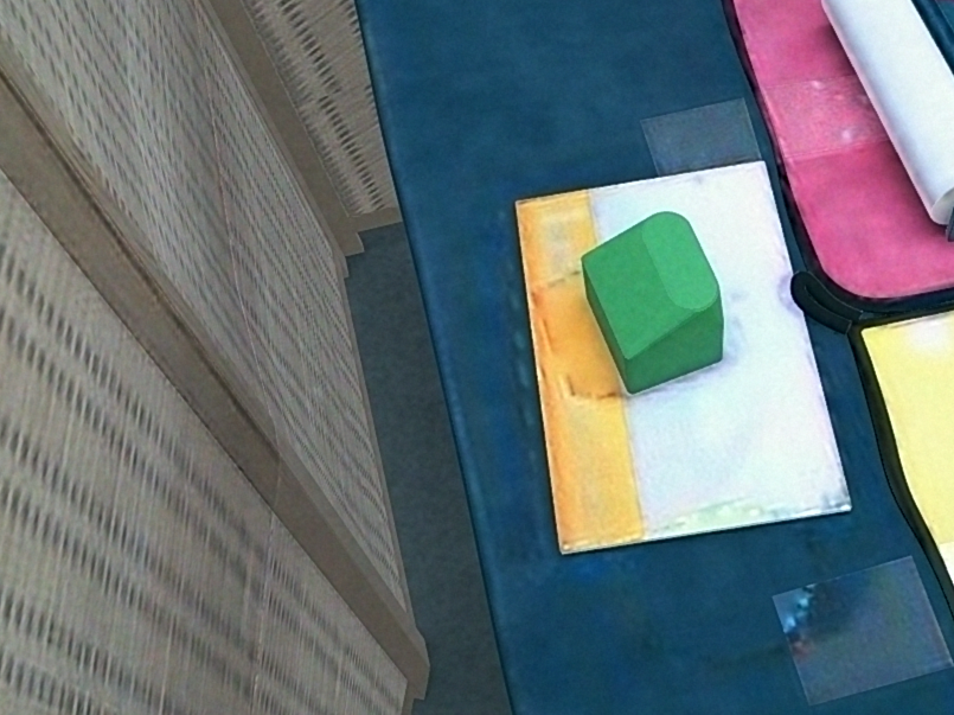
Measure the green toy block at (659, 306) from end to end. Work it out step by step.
Real span ≈ 8.1 cm
Edge pixels: (626, 230), (688, 373)
Span in pixels = √((688 - 626)² + (373 - 230)²) = 156 px
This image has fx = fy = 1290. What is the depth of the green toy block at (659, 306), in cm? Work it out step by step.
Distance = focal length · real span / span in pixels = 1290 · 8.1 / 156 = 67.0 cm
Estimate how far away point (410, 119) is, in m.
0.780
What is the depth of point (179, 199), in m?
0.842
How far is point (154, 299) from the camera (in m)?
0.659
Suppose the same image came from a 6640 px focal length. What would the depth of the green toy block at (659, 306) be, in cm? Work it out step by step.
Distance = focal length · real span / span in pixels = 6640 · 8.1 / 156 = 344.8 cm
